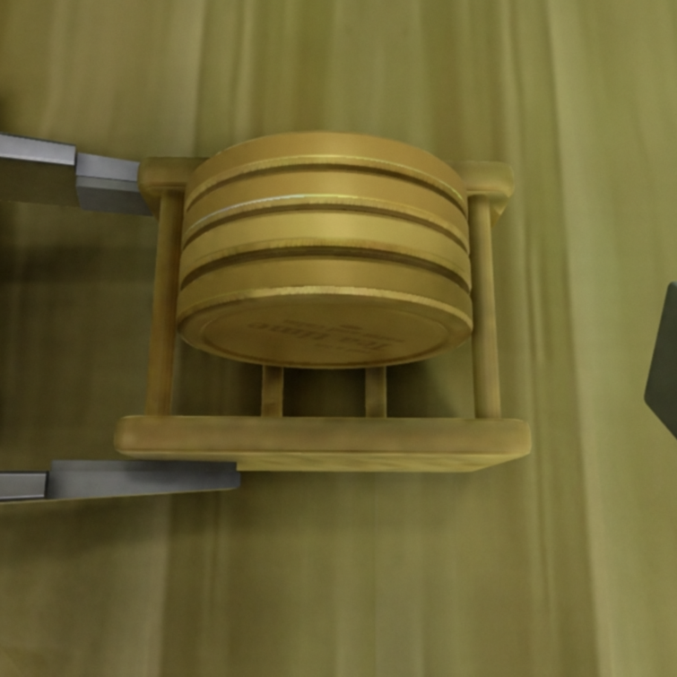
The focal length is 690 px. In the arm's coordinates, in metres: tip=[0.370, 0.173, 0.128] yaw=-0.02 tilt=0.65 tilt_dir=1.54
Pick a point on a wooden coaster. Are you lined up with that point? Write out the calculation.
Wooden coaster: at (334, 187)
Where the gripper would land if lowered vertically: (320, 440)
Error right in the image ≈ 0.002 m
Error up in the image ≈ 0.045 m
Image right, in the arm's axes = (cos(yaw), sin(yaw)) = (cos(-0.02), sin(-0.02)) = (1.000, -0.020)
Image up, in the arm's axes = (-sin(yaw), cos(yaw)) = (0.020, 1.000)
Move = error right × image right + error up × image up = 0.002 × (1.000, -0.020) + 0.045 × (0.020, 1.000) = (0.003, 0.045) m
Goal = tip + move = (0.370, 0.173) + (0.003, 0.045) = (0.373, 0.218) m
Distance to move = √(0.003² + 0.045²) = 0.045 m
Lined up (within 0.02 m)? 0.045 ≥ 0.02, so no
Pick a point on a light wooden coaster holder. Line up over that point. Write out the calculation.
Light wooden coaster holder: at (164, 189)
Where the gripper would land if lowered vertically: (320, 440)
Error right in the image ≈ -0.042 m
Error up in the image ≈ 0.058 m
Image right, in the arm's axes = (cos(yaw), sin(yaw)) = (cos(-0.02), sin(-0.02)) = (1.000, -0.020)
Image up, in the arm's axes = (-sin(yaw), cos(yaw)) = (0.020, 1.000)
Move = error right × image right + error up × image up = -0.042 × (1.000, -0.020) + 0.058 × (0.020, 1.000) = (-0.041, 0.059) m
Goal = tip + move = (0.370, 0.173) + (-0.041, 0.059) = (0.329, 0.232) m
Distance to move = √((-0.041)² + 0.059²) = 0.072 m
Lined up before the move (within 0.02 m)? 0.072 ≥ 0.02, so no
